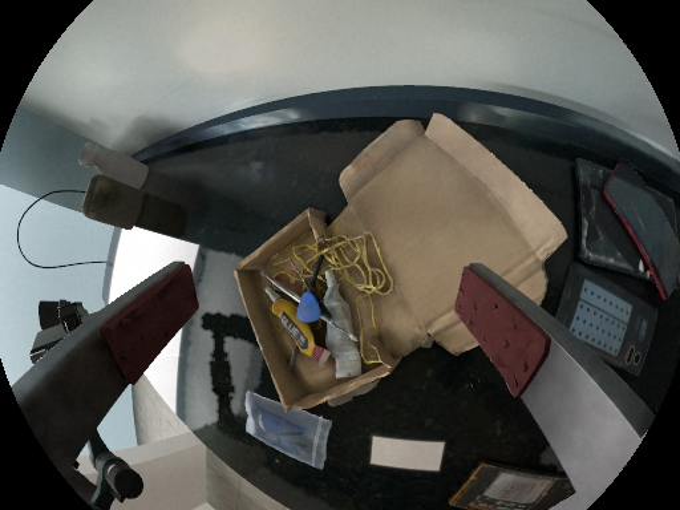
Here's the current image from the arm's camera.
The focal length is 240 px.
(1) Determine if the cardboard box located at <397, 178> is positioned left of the end effector.
A. Yes
B. No
Solution: B
(2) How far ahead of the fingertips, along the approach axis, is pixel <339, 434>?
A. 79 mm
B. 294 mm
C. 152 mm
D. 566 mm
Solution: A
(3) Should you shift left or right to be lined up with the yellow glue tube located at <300, 335>?
A. right
B. left
Solution: B
(4) Pixel <500, 142> is the target. How far do I shift sideways and vertically to align?
A. 182 mm left; 83 mm down
B. 182 mm left; 83 mm up
C. 182 mm right; 83 mm up
D. 182 mm right; 83 mm down
Solution: C
(5) How far to go forward till I'm level with the cardboard box located at <397, 178>?
A. 86 mm
B. 175 mm
Solution: B
(6) Which of pixel <322, 409> and the red framed phone located at <606, 190> sits nearer to my fingertips?
A. the red framed phone located at <606, 190>
B. pixel <322, 409>
Solution: B
